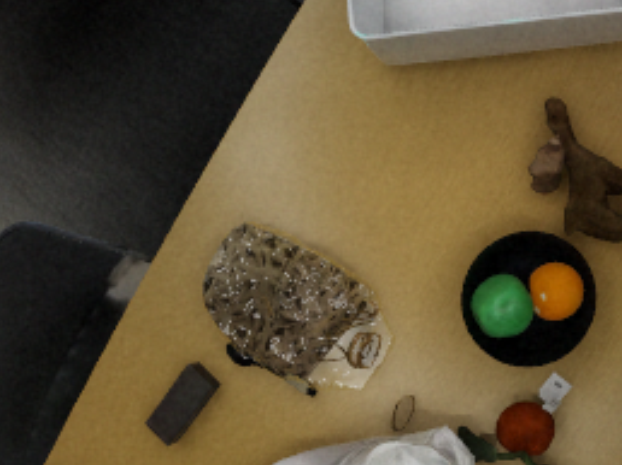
Prompt: How far is the brown toy moose @ (584, 191) from me, looking through this camera?
a. 446 millimetres
b. 810 millimetres
c. 1468 millimetres
d. 246 millimetres
Response: b

Prompt: Determine whether the spot at pixel (594, 37) is positioned farther from the camera than the spot at pixel (271, 172).
a. Yes
b. No
Response: b

Prompt: Where along the depth axis is the spot at pixel (514, 102), counting from the camera?
a. 889 millimetres
b. 550 millimetres
Response: a

Prompt: Estimate depth: the spot at pixel (536, 350).
a. 426 millimetres
b. 852 millimetres
c. 213 millimetres
d. 1704 millimetres
Response: b

Prompt: So is the spot at pixel (391, 162) further from the camera than 500 millimetres, would you say?
a. No
b. Yes
Response: b

Prompt: Please tell me the depth of the spot at pixel (191, 208) as seen from the camera.
a. 324 millimetres
b. 572 millimetres
c. 1010 millimetres
Response: c

Prompt: Give the 3D distance separating the brown toy moose @ (584, 191) and the spot at pixel (191, 208).
a. 801 millimetres
b. 558 millimetres
Response: b

Prompt: Find the distance between the spot at pixel (495, 324) and the camera.
a. 3196 millimetres
b. 812 millimetres
c. 1611 millimetres
Response: b

